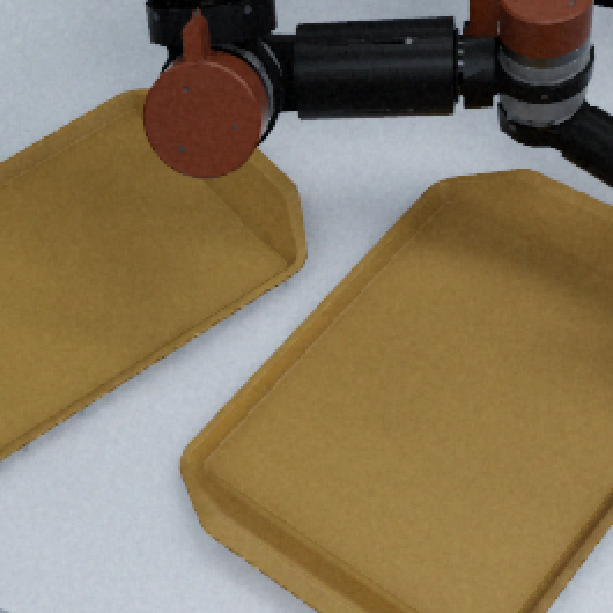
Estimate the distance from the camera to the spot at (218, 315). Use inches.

From the viewpoint of this photo, the spot at (218, 315) is 44.9 inches away.

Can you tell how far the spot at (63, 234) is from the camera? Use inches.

As far as I can tell, the spot at (63, 234) is 48.7 inches from the camera.

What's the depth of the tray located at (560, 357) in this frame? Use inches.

The image puts the tray located at (560, 357) at a depth of 42.9 inches.

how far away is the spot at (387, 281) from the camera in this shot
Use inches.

The camera is separated from the spot at (387, 281) by 45.6 inches.

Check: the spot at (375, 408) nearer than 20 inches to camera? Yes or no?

no

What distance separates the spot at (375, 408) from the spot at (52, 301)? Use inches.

Going straight from the spot at (375, 408) to the spot at (52, 301) covers 12.7 inches.

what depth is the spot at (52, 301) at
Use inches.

Looking through the camera, the spot at (52, 301) is about 46.8 inches away.

